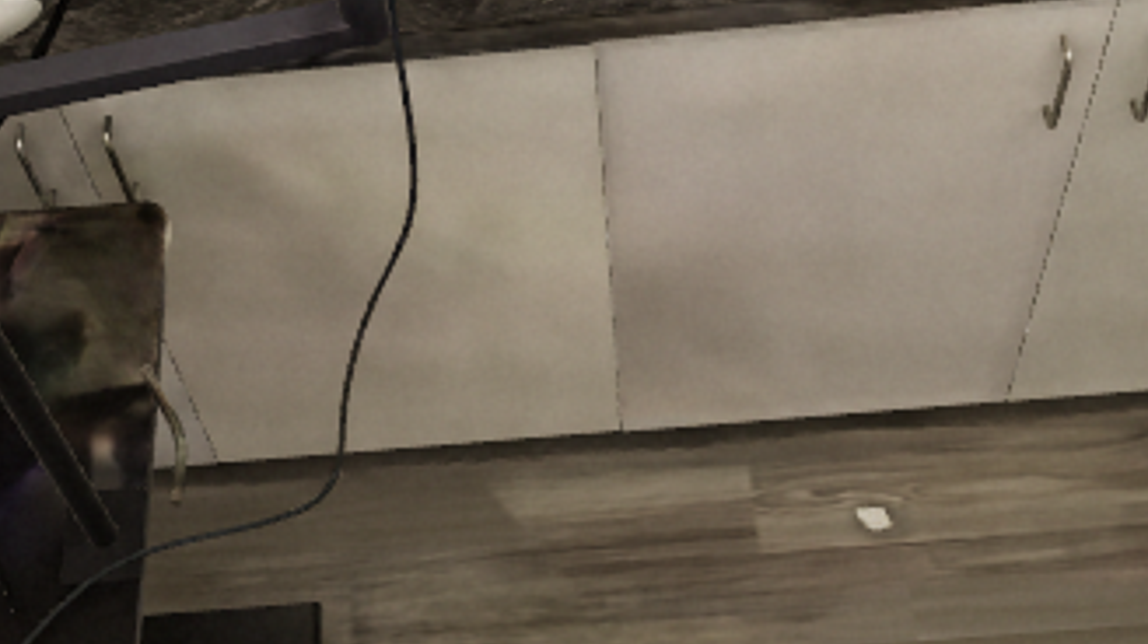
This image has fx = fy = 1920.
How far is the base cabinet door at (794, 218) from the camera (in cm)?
190.3
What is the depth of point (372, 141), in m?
1.77
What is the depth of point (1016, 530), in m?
2.27
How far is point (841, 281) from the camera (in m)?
2.01
